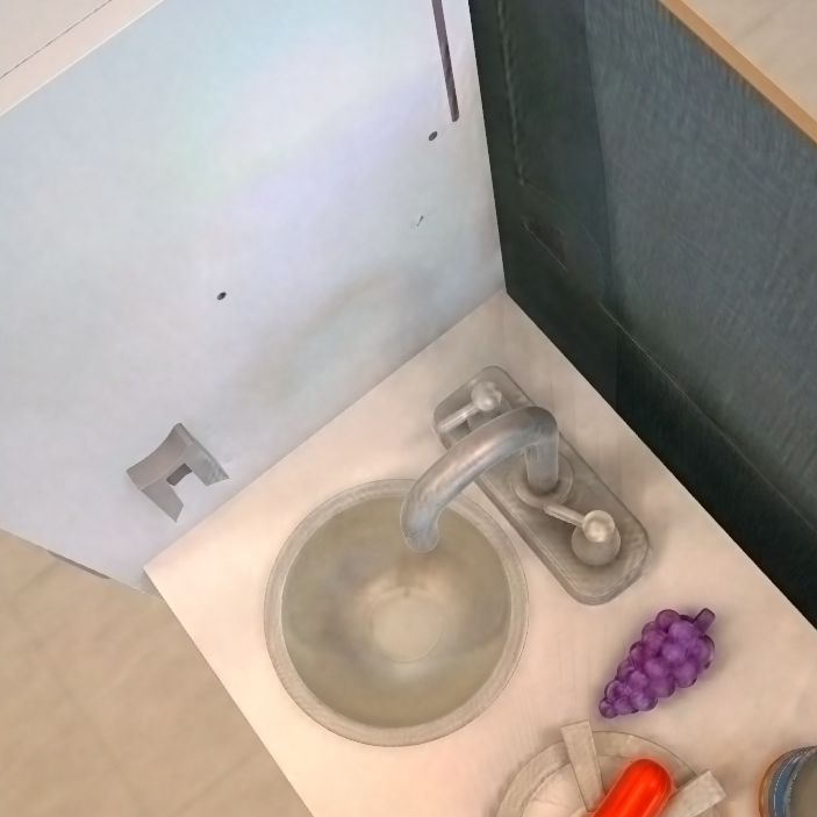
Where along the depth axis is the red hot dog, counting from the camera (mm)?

562 millimetres

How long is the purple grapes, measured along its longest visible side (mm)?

70 millimetres

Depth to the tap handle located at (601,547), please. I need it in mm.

606 millimetres

